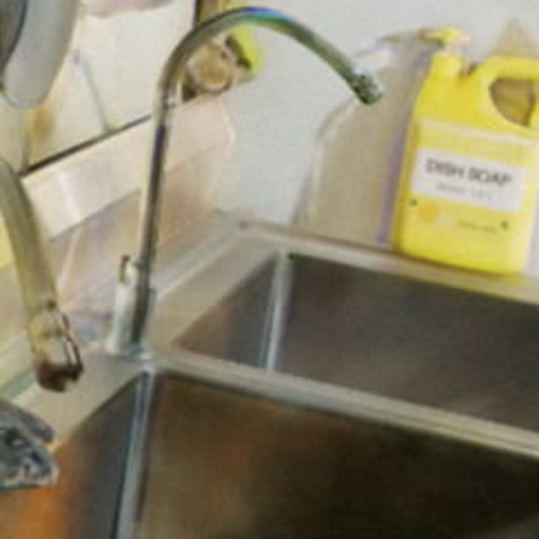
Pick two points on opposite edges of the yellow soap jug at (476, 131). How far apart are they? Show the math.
Physical size: about 22.7 cm
Edges: (450, 263), (491, 58)
Apparent size = sqrt((491 - 450)^2 + (263 - 58)^2) = 209 px
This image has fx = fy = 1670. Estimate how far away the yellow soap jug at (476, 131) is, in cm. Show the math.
Distance from the camera = focal length * physical size / apparent size = 1670 * 22.7 / 209 = 181.4 cm
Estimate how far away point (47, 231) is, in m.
1.40
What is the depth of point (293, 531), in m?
1.39
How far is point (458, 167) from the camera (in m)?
1.81
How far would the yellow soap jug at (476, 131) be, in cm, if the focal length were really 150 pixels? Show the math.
Distance from the camera = focal length * physical size / apparent size = 150 * 22.7 / 209 = 16.3 cm
